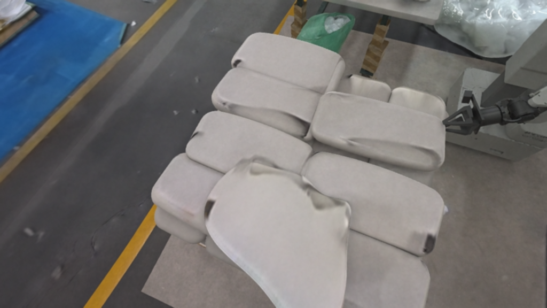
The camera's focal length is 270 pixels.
Relative to the camera, is the spot at x=483, y=258 nearer than the spot at x=428, y=184?
A: Yes B: No
B
Between the cushion at pixel x=409, y=149 and the spot at x=148, y=249, what's the distance?
A: 236.3 inches B: 64.1 inches C: 153.0 inches D: 99.0 inches
B
What is the distance between the camera and the cushion at pixel x=409, y=149?
A: 15.6 inches B: 33.4 inches
B
